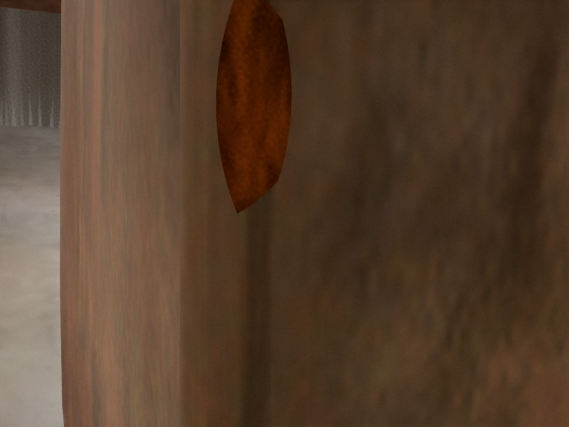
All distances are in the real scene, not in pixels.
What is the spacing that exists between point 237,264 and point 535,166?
1.3 centimetres

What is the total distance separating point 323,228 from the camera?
0.062 feet

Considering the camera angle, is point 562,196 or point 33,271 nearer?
point 562,196

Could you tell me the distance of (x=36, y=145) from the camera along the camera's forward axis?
4.870ft

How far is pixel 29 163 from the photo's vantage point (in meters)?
1.363

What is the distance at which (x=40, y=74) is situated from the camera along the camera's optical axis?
1.596 meters

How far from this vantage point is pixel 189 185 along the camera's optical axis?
0.061 ft

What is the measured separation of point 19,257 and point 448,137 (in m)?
1.069

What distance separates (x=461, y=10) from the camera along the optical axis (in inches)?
0.78

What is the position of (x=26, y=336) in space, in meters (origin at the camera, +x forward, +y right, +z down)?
(0.801, -0.364, 0.174)

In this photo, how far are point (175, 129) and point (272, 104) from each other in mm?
61

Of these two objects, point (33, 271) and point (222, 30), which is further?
point (33, 271)

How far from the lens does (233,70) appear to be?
0.076 metres

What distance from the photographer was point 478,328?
2.3 cm

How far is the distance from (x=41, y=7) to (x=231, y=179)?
60.83 inches

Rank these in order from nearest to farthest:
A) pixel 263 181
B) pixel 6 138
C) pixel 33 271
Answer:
1. pixel 263 181
2. pixel 33 271
3. pixel 6 138

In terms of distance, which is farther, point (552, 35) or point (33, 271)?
point (33, 271)

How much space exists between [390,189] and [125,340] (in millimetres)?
18

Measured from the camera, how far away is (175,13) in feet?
0.061

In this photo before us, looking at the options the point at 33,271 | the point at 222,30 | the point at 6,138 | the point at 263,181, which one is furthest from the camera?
the point at 6,138

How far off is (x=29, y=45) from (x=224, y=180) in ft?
5.716

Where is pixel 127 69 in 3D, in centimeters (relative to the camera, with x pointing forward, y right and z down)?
(2.6, -0.7, -0.7)

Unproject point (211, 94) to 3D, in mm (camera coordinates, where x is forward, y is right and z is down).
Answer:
(18, -2, -4)
